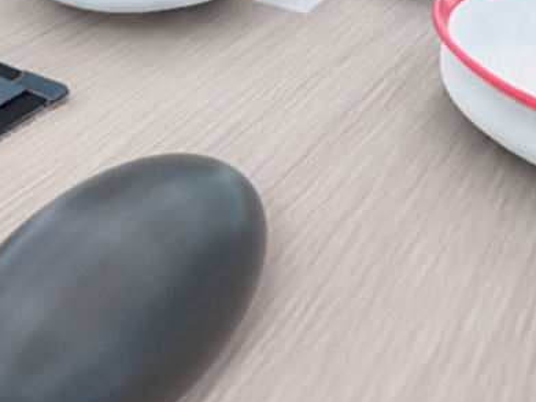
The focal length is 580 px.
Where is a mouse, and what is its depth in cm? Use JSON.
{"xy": [170, 288], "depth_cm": 12.9}
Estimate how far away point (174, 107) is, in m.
0.23
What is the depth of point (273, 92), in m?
0.24
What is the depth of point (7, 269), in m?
0.13
